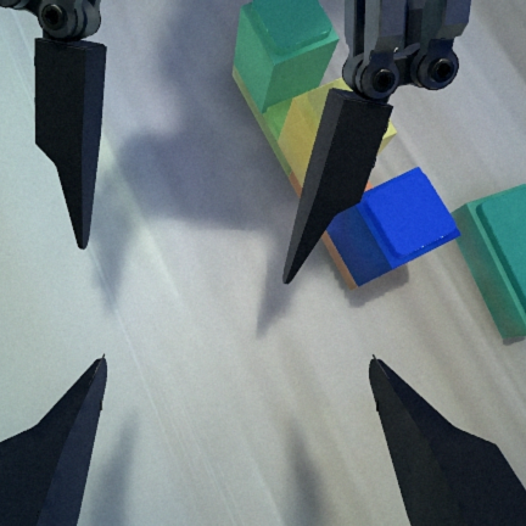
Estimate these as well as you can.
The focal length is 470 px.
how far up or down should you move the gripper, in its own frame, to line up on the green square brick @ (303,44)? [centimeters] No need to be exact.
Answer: 7 centimeters up.
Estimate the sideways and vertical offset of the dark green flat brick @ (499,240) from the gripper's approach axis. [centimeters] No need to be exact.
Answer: 12 centimeters to the right and 1 centimeter down.
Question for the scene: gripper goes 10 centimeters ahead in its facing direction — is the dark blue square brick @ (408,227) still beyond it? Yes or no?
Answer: No.
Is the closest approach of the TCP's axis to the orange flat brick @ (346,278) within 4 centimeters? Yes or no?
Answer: No.
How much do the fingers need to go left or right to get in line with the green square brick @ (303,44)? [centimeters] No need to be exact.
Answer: 3 centimeters to the right.
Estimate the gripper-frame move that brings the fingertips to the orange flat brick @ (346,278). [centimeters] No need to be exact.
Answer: You'd move 6 centimeters to the right, 3 centimeters down and 9 centimeters forward.
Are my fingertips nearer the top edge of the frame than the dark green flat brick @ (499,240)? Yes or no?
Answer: No.
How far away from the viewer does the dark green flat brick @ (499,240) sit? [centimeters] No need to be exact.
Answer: About 21 centimeters.
